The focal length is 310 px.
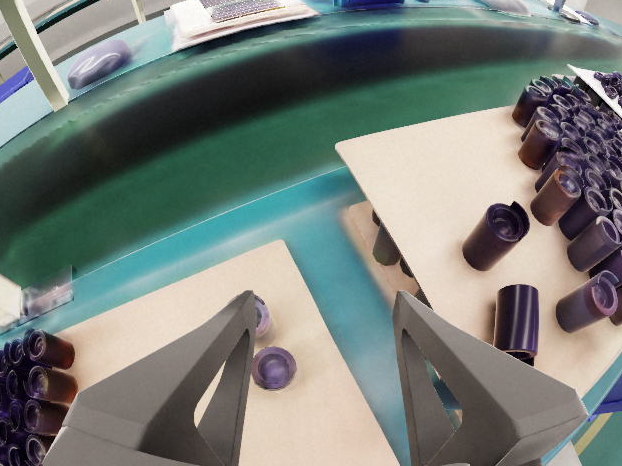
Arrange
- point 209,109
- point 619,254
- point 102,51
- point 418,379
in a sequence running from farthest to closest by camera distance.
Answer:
point 102,51
point 209,109
point 619,254
point 418,379

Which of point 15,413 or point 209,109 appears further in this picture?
point 209,109

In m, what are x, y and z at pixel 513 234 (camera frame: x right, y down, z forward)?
(0.132, 0.001, 0.172)

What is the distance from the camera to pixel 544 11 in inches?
34.59

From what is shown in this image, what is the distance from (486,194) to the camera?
236 millimetres

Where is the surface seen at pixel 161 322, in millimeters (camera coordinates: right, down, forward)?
(-133, 80, 246)

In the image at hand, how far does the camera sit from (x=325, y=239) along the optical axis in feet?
0.947

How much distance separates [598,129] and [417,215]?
272mm

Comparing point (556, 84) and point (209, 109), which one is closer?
point (556, 84)

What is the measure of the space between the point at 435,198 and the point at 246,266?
17.3cm

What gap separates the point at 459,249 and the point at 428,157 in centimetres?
9.4

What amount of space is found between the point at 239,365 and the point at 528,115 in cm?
36.7

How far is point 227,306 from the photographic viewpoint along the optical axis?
0.093 m

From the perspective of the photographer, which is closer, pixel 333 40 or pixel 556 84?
pixel 556 84

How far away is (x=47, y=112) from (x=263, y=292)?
0.667 metres

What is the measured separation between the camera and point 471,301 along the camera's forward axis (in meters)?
0.189

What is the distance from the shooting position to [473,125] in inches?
11.18

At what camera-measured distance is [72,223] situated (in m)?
0.319

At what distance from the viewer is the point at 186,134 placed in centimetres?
38.9

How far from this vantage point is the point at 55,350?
0.198 meters

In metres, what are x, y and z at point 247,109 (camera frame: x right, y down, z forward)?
(-0.090, -0.175, 0.410)

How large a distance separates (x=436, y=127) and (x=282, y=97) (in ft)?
0.780

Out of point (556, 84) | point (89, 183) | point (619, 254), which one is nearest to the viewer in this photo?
point (619, 254)
